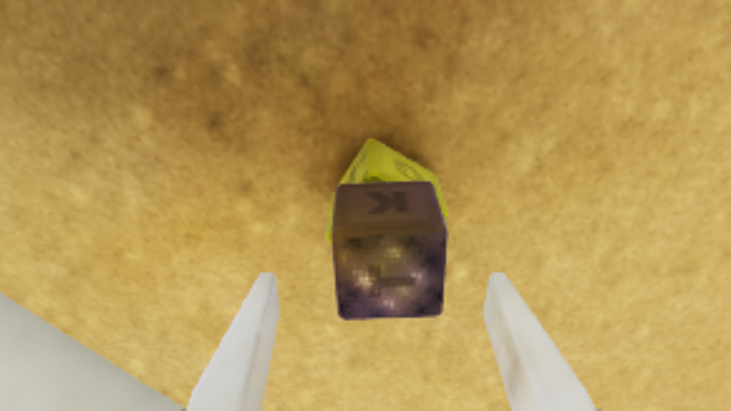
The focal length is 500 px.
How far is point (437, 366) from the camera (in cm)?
28.7
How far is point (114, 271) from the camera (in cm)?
24.9
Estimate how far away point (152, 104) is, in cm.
20.4
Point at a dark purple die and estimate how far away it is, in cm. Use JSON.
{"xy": [376, 273], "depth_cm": 16.0}
